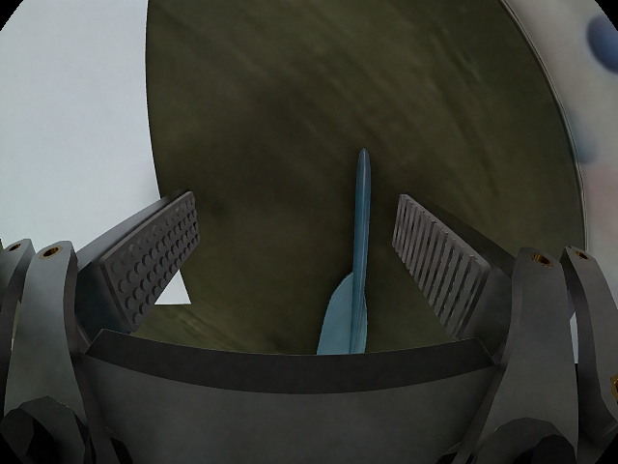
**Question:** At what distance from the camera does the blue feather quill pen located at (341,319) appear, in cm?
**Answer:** 14.6

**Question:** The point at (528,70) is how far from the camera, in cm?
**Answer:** 10.2

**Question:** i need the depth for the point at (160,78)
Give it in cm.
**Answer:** 9.5

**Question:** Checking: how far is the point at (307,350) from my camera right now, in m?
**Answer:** 0.158

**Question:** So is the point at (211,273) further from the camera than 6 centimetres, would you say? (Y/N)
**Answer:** Y

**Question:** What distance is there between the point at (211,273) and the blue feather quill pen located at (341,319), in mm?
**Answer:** 80

